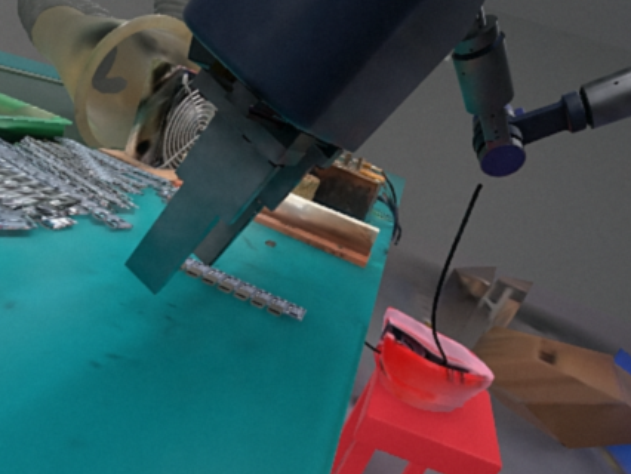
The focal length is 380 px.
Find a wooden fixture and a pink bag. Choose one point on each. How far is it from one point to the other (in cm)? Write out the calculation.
Wooden fixture: pixel (348, 242), depth: about 38.8 cm
Pink bag: pixel (415, 391), depth: about 67.2 cm
Offset in the image plane: about 30.5 cm
Depth offset = 67.2 - 38.8 = 28.4 cm
Distance = sqrt(offset in the image plane^2 + depth offset^2) = sqrt(30.5^2 + 28.4^2) = 41.7 cm
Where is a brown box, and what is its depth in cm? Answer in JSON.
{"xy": [568, 378], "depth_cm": 156.5}
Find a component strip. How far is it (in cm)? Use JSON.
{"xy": [258, 295], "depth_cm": 22.9}
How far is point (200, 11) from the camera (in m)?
0.086
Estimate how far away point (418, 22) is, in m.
0.103
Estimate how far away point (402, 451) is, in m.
0.636
